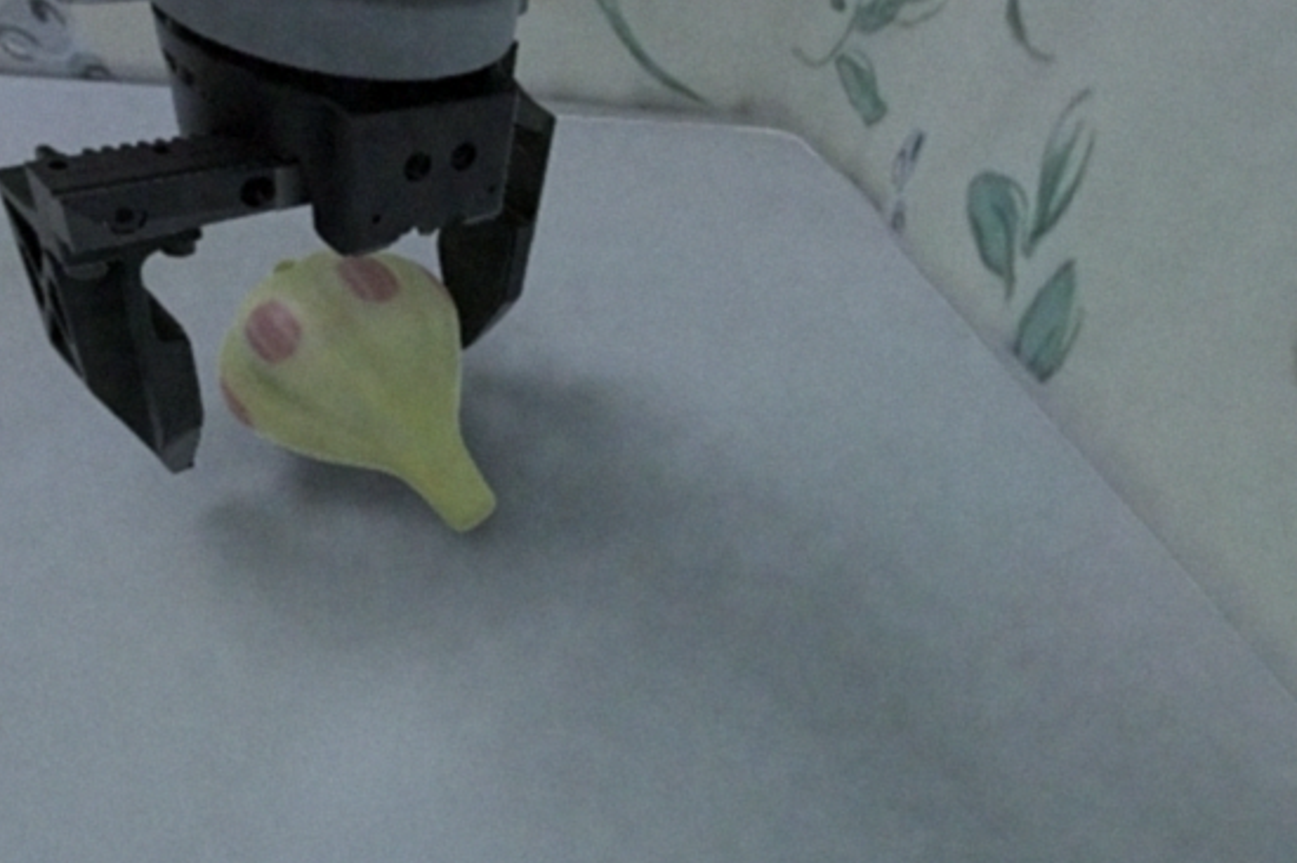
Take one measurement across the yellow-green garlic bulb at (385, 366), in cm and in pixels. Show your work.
Real size: about 5.4 cm
Endpoints: (339, 463), (431, 271)
Apparent size = sqrt((431 - 339)^2 + (463 - 271)^2) = 213 px
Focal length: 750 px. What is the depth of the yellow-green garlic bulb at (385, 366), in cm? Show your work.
Depth = focal length * real size / apparent size = 750 * 5.4 / 213 = 19.0 cm
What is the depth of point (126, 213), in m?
0.115
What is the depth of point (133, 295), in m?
0.128
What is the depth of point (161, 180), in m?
0.116
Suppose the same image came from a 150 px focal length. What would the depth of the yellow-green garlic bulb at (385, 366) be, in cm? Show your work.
Depth = focal length * real size / apparent size = 150 * 5.4 / 213 = 3.8 cm
